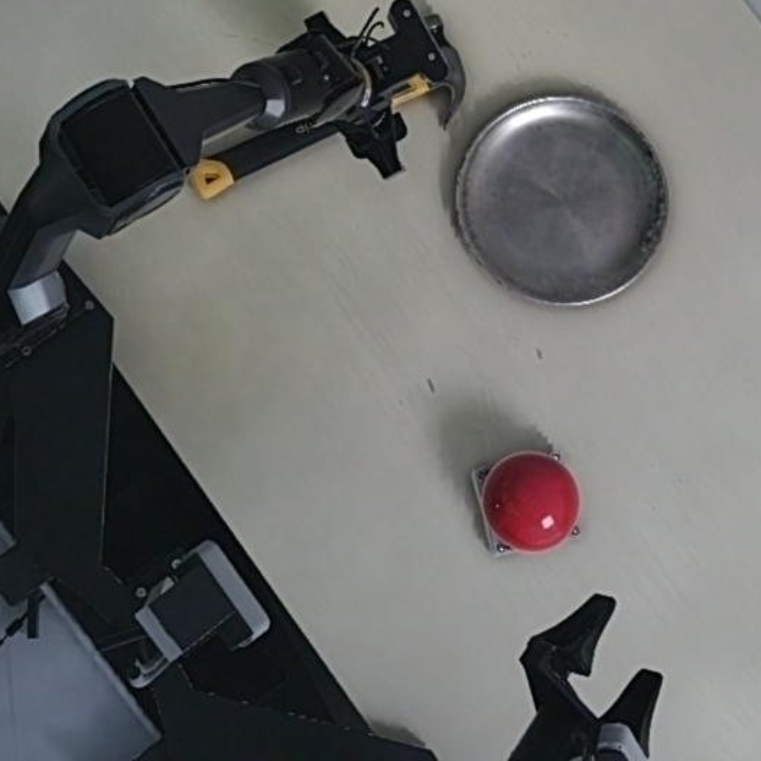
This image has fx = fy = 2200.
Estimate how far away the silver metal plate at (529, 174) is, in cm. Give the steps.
Real size ≈ 20.3 cm
Edge pixels: (456, 200), (668, 200)
Size in the image = 668 − 456 = 212 px
Distance from the camera = focal length × real size ÷ size in the image = 2200 × 20.3 ÷ 212 = 210.7 cm
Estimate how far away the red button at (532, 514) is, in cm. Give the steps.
Real size ≈ 9.0 cm
Edge pixels: (517, 453), (542, 551)
Size in the image = √((542 − 517)² + (551 − 453)²) = 101 px
Distance from the camera = focal length × real size ÷ size in the image = 2200 × 9.0 ÷ 101 = 196.0 cm
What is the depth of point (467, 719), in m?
2.002
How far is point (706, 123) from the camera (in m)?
2.127
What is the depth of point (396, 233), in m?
2.082
